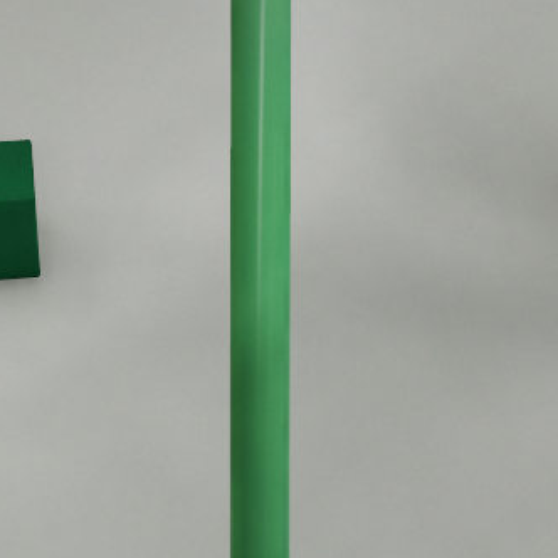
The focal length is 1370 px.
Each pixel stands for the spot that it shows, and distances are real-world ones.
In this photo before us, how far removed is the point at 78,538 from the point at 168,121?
298 mm

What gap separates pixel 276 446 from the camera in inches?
7.25

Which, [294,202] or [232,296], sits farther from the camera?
[294,202]

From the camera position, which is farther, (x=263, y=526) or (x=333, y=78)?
(x=333, y=78)

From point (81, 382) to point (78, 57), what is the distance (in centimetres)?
28.1

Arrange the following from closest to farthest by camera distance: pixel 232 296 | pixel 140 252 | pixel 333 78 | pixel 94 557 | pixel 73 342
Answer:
pixel 232 296 → pixel 94 557 → pixel 73 342 → pixel 140 252 → pixel 333 78

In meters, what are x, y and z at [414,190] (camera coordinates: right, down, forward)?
(0.072, -0.047, 0.736)

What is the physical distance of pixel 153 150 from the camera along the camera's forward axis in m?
0.754

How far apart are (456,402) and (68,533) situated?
180 mm

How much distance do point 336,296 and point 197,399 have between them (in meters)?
0.096

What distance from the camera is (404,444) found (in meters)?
0.595

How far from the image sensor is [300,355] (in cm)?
63.4

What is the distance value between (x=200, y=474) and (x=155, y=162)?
225mm

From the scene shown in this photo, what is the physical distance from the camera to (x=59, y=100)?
2.588ft

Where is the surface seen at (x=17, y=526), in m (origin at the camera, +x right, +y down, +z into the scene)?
(-0.103, 0.097, 0.550)

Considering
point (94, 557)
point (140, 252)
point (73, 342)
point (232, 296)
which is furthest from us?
point (140, 252)

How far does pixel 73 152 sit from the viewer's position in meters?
0.749

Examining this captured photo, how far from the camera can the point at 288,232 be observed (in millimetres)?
183

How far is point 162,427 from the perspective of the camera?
23.43 inches

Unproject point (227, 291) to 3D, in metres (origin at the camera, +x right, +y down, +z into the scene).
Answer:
(-0.025, 0.006, 0.665)

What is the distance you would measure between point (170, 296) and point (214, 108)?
168mm

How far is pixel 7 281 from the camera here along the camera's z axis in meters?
0.663
